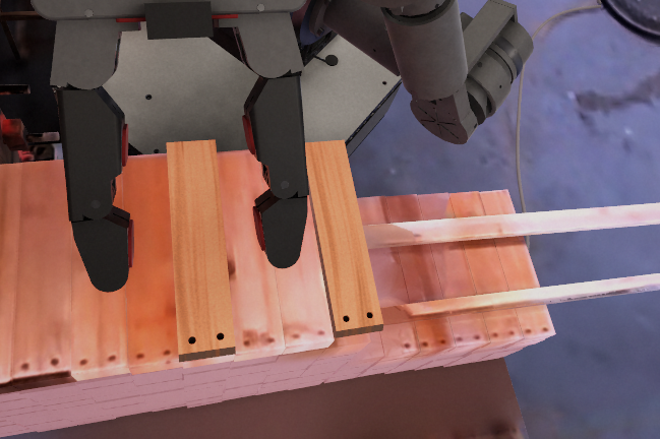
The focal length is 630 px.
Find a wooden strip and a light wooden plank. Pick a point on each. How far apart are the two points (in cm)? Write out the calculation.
Wooden strip: at (585, 292), depth ≈ 73.8 cm
Light wooden plank: at (200, 292), depth ≈ 49.1 cm
Gap across the image ≈ 40.1 cm
Depth gap = 73.8 - 49.1 = 24.7 cm
Total distance = sqrt(gap across the image^2 + depth gap^2) = sqrt(40.1^2 + 24.7^2) = 47.1 cm
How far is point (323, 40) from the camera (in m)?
1.307
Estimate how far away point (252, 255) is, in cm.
54.2
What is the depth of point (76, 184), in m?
0.418
